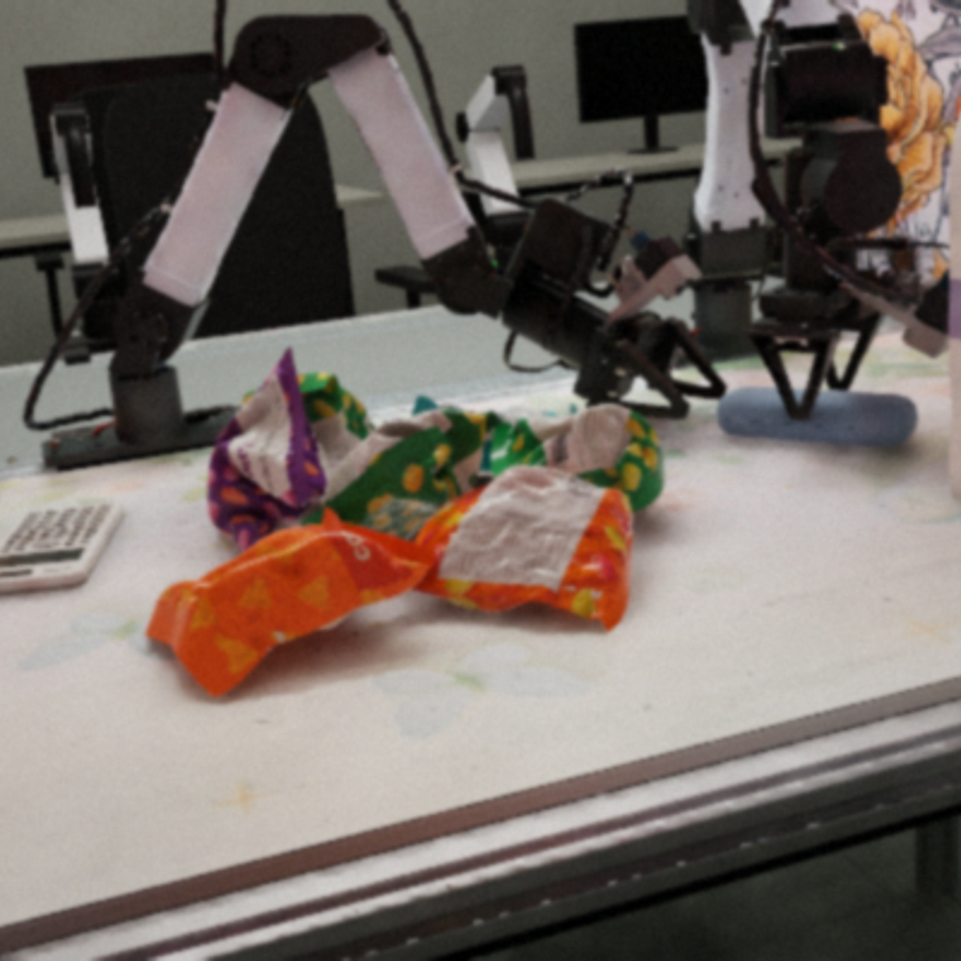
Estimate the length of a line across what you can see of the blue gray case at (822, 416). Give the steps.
Actual size ≈ 16.1 cm
Edges: (716, 410), (917, 422)
Size in pixels = √((917 − 716)² + (422 − 410)²) = 201 px
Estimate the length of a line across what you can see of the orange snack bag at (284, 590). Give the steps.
Actual size ≈ 14.6 cm
Edges: (175, 651), (388, 533)
Size in pixels = √((388 − 175)² + (651 − 533)²) = 244 px
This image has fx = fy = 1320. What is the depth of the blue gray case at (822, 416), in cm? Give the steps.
Depth = focal length × actual size ÷ size in pixels = 1320 × 16.1 ÷ 201 = 105.7 cm
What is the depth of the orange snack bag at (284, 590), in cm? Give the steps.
Depth = focal length × actual size ÷ size in pixels = 1320 × 14.6 ÷ 244 = 79.0 cm
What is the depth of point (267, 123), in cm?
113.9
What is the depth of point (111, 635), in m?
0.81
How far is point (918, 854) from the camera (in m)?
1.72
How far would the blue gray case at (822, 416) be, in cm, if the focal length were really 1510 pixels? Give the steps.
Depth = focal length × actual size ÷ size in pixels = 1510 × 16.1 ÷ 201 = 121.0 cm
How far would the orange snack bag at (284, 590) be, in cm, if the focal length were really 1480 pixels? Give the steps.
Depth = focal length × actual size ÷ size in pixels = 1480 × 14.6 ÷ 244 = 88.6 cm
